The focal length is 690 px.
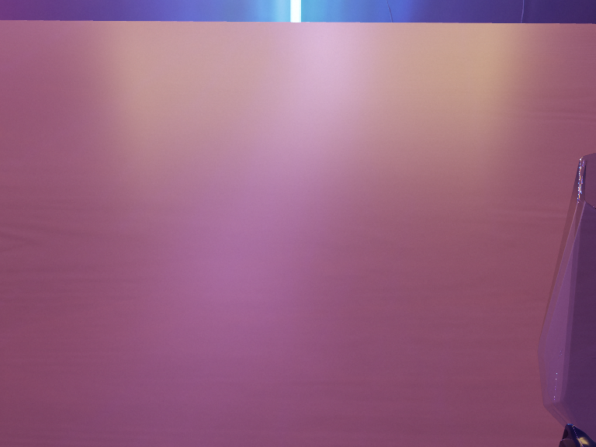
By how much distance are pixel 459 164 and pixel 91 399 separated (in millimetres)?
276

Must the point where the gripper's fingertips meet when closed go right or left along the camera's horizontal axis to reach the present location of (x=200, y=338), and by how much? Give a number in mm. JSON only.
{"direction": "left", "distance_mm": 38}

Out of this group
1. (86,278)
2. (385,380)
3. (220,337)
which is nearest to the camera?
(385,380)

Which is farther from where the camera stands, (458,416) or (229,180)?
(229,180)

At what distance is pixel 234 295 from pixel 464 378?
118mm

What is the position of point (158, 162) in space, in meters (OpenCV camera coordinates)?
(-0.092, -0.040, 0.455)

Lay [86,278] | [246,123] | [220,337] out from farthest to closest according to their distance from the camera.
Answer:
[246,123] → [86,278] → [220,337]

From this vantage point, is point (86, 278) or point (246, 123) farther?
point (246, 123)

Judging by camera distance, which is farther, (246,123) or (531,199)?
(246,123)

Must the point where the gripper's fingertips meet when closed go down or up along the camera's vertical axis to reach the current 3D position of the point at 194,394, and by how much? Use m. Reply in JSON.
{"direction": "down", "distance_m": 0.038}

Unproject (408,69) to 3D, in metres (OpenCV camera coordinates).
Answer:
(0.094, -0.131, 0.585)

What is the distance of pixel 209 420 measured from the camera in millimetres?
281

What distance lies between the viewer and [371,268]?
1.188ft

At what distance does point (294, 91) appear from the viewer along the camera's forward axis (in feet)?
1.80

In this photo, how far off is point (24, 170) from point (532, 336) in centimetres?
32.6

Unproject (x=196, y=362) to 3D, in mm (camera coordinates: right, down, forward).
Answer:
(-45, 62, 307)

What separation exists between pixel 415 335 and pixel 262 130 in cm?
22.3

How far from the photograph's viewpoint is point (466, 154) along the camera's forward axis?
1.518 ft

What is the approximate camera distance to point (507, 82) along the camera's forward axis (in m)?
0.56

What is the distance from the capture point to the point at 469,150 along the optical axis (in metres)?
0.47

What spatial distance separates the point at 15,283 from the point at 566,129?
0.38 metres

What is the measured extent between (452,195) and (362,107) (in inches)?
5.24

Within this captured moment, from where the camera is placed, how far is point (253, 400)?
29.0cm

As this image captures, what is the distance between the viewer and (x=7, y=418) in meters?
0.28

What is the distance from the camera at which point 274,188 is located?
1.405ft

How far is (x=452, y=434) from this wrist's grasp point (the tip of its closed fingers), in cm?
18.6

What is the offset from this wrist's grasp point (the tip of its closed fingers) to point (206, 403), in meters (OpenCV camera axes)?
(-0.031, 0.041, 0.179)
